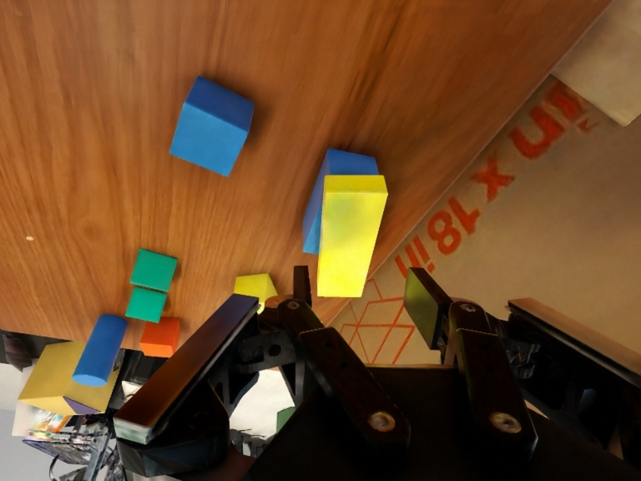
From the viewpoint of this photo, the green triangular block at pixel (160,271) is 0.26m away.
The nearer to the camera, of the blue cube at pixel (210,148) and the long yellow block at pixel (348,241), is the blue cube.
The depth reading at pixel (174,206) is 0.22m.
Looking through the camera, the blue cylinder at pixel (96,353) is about 0.30m away.
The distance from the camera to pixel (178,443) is 0.07m.
